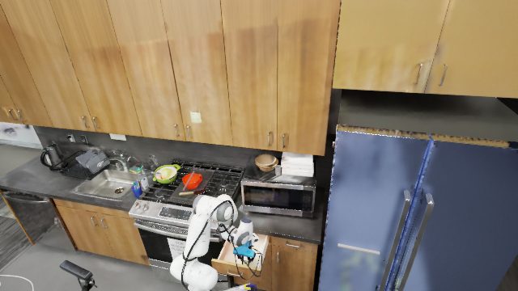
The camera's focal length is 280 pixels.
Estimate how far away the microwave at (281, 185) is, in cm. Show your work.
Physical span ≈ 53.6 cm
Opposite edges: (241, 183), (315, 188)
Apparent span = √((315 - 241)² + (188 - 183)²) = 74 px
Depth = focal length × physical span / apparent span = 280 × 53.6 / 74 = 202.8 cm
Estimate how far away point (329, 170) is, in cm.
233.1
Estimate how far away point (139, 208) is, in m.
2.168
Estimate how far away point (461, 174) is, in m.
1.235
